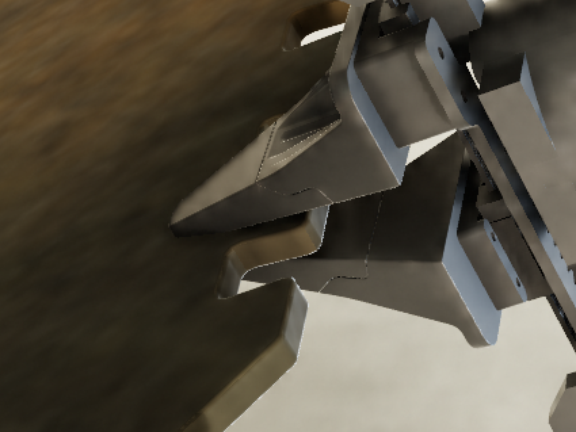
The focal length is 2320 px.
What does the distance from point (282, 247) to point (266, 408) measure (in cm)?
19.1

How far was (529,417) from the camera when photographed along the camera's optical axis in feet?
2.205

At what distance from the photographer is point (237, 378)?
1.637ft

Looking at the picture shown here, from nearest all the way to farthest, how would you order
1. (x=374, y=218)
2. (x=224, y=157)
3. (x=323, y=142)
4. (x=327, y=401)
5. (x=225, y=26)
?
(x=323, y=142)
(x=374, y=218)
(x=224, y=157)
(x=225, y=26)
(x=327, y=401)

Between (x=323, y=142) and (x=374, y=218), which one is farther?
(x=374, y=218)

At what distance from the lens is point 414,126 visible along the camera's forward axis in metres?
0.519

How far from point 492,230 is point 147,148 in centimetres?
11.5

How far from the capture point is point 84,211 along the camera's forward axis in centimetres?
60.4

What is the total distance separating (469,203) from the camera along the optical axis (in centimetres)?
55.0

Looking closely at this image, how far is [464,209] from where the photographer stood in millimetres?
549

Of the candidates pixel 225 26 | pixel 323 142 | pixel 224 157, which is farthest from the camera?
pixel 225 26

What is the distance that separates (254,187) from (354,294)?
0.035 m

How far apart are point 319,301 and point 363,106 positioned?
0.264 metres

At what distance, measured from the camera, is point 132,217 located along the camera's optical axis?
58.8 centimetres

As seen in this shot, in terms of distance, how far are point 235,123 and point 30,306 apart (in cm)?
7.4

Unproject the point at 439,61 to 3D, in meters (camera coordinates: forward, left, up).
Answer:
(0.508, -0.033, 0.034)

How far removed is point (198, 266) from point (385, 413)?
16.7 centimetres

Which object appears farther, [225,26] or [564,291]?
[225,26]

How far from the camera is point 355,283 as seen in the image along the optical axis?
0.545 metres

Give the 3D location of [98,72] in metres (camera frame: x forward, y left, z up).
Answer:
(0.678, 0.055, 0.042)

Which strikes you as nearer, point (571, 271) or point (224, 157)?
point (571, 271)

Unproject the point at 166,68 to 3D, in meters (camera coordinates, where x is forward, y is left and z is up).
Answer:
(0.656, 0.034, 0.042)

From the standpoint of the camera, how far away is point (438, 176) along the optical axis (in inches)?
22.00
